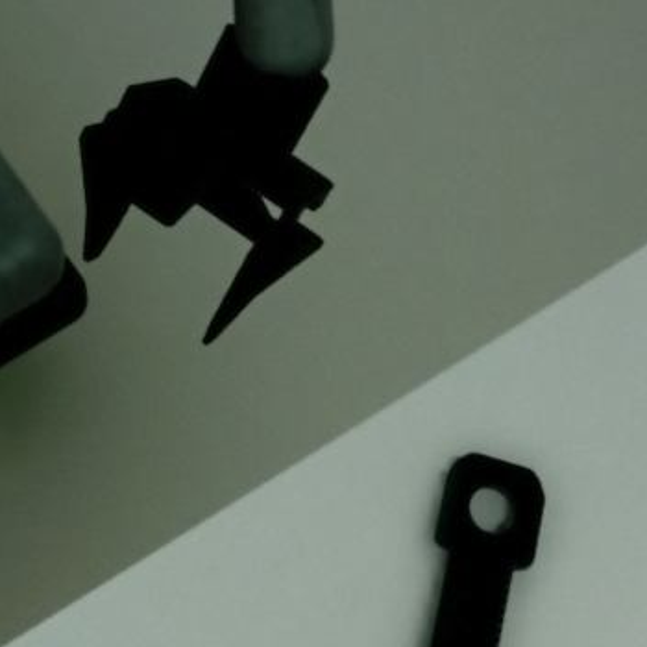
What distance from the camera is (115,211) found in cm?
58.3

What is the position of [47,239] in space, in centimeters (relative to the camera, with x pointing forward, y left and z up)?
(91.8, 23.7, 7.1)

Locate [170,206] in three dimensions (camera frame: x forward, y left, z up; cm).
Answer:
(44.7, 6.3, 4.8)

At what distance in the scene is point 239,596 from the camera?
29.0cm

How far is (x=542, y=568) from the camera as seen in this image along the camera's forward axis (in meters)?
0.306

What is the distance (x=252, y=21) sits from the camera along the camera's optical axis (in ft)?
1.614

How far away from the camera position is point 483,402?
1.057ft

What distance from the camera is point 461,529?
30.0cm

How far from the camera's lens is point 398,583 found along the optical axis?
29.8 centimetres

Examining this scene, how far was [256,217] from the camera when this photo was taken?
1.706 feet

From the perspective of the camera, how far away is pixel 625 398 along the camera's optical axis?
330 millimetres
